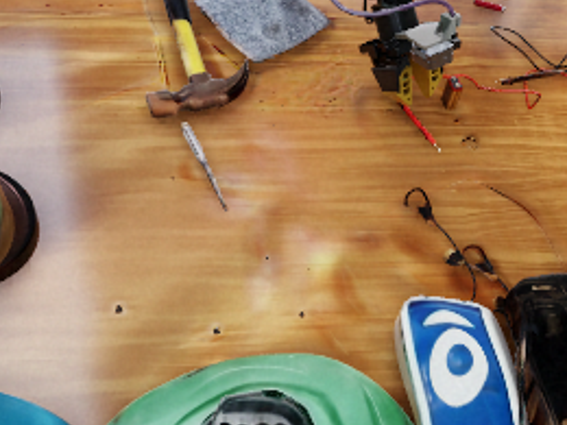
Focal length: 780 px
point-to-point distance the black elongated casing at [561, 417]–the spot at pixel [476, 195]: 12.7 in.
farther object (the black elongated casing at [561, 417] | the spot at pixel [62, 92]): The spot at pixel [62, 92].
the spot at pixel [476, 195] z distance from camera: 40.2 in.
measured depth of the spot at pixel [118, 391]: 33.1 in.
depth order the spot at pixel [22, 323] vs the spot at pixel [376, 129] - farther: The spot at pixel [376, 129].
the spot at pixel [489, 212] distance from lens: 39.6 in.
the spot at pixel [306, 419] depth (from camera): 30.3 in.
